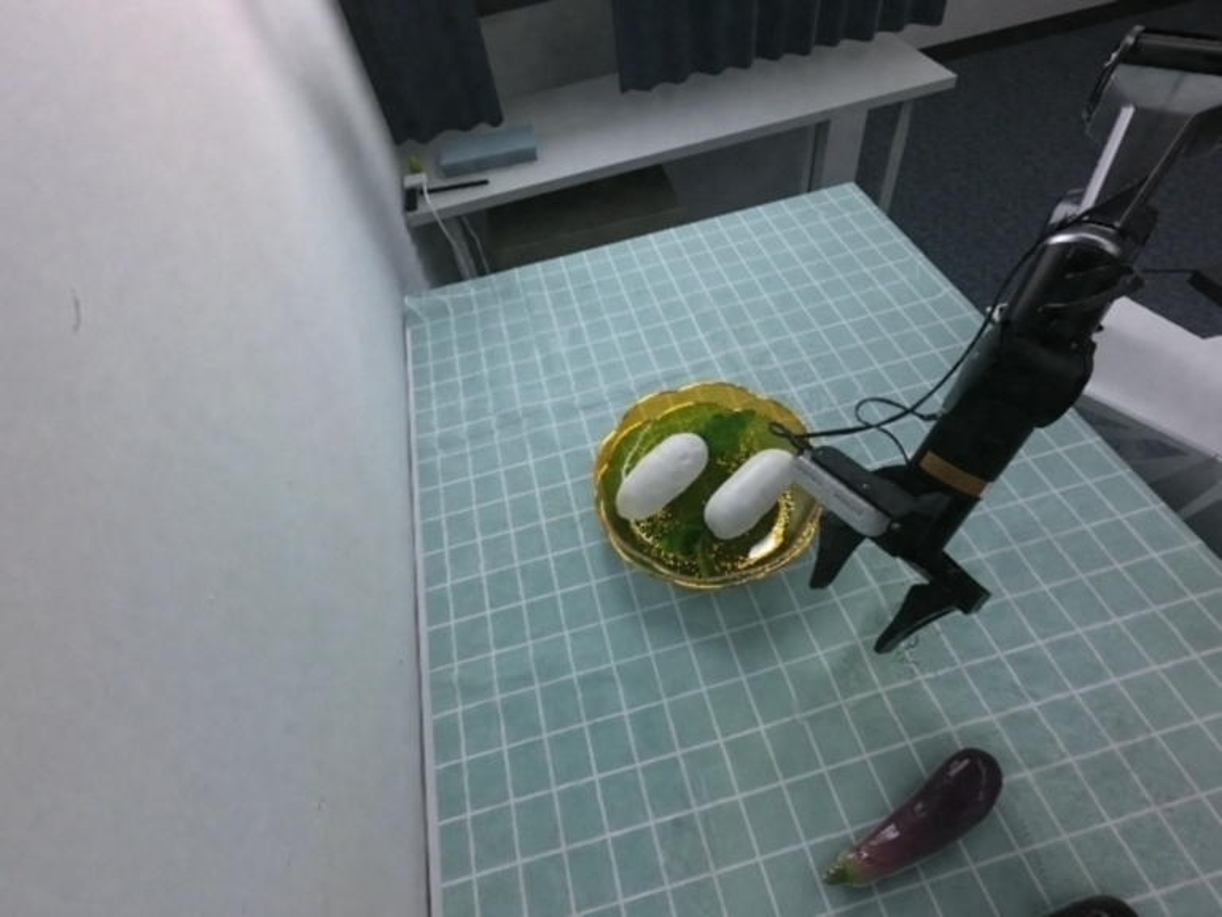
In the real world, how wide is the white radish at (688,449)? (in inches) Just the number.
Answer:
2.1
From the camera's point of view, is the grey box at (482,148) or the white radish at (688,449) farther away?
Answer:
grey box
